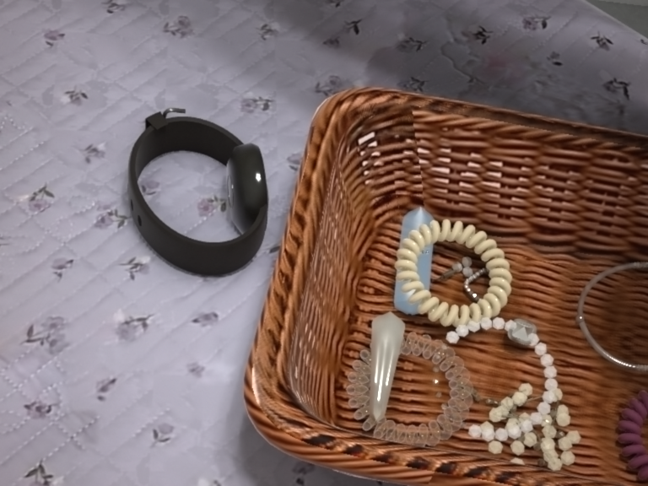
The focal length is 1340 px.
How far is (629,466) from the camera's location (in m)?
0.561

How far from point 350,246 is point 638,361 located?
0.140m

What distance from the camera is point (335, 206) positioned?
1.957 feet

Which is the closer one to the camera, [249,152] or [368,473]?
[368,473]

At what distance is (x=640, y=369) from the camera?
23.41 inches

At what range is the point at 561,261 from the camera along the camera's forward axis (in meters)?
0.631

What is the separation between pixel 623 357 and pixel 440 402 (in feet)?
0.291

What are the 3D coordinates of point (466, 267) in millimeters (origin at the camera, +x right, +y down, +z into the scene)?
(66, 12, 619)

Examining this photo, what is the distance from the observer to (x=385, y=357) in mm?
564

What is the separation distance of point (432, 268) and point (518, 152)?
0.067 metres

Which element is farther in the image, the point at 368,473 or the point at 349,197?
the point at 349,197

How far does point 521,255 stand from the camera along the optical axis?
63.2 centimetres

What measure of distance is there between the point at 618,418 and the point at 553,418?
0.032 metres

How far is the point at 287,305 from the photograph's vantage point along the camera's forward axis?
1.763 ft

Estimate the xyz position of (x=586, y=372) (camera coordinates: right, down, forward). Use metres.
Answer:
(0.117, 0.058, 0.594)

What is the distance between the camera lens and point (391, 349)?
56.5 centimetres

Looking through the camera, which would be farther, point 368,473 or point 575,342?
point 575,342
